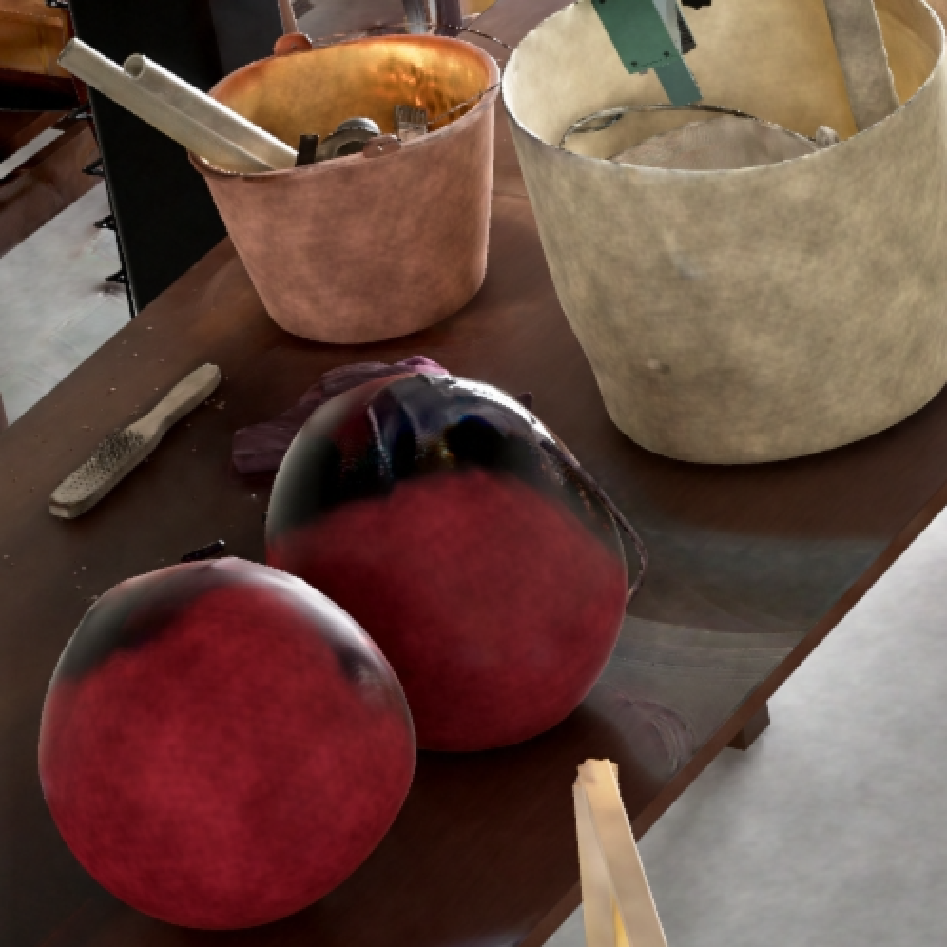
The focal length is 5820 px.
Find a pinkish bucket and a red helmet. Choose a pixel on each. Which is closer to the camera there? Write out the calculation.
Pinkish bucket: pixel (415, 225), depth ≈ 477.4 cm
Red helmet: pixel (502, 599), depth ≈ 422.4 cm
Depths: 422.4 < 477.4
Closer to the camera: red helmet
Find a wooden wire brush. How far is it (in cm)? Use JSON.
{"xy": [75, 493], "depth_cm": 467.3}
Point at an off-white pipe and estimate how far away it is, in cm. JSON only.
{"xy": [177, 96], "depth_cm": 463.7}
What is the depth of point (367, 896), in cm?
418.5
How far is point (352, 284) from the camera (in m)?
4.79
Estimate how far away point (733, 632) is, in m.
4.41
